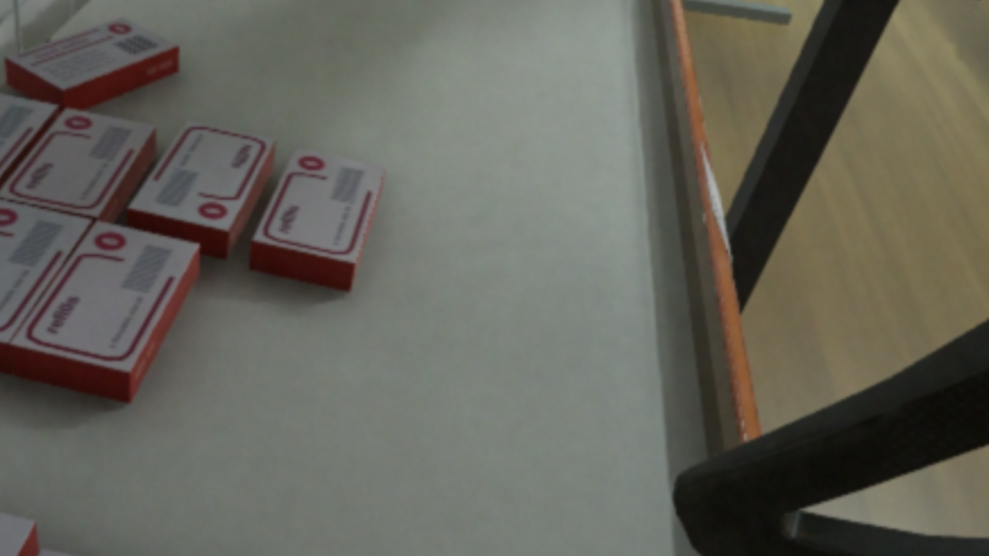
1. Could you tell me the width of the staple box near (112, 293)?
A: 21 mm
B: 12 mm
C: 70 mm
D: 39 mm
D
